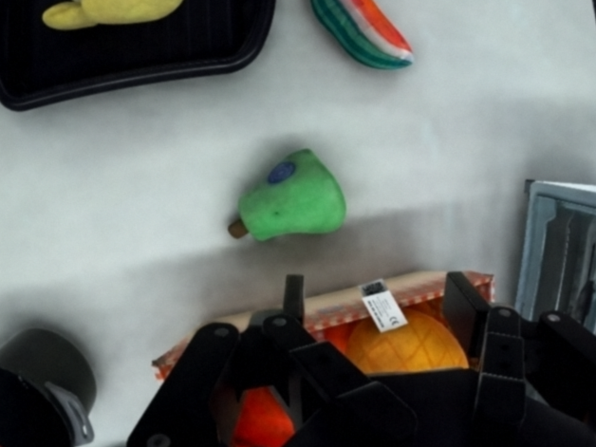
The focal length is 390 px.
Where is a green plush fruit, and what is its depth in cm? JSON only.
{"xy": [288, 191], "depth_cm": 28.4}
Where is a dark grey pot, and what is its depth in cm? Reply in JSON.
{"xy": [50, 409], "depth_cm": 32.1}
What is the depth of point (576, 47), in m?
0.368
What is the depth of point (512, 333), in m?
0.114
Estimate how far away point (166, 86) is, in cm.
28.8
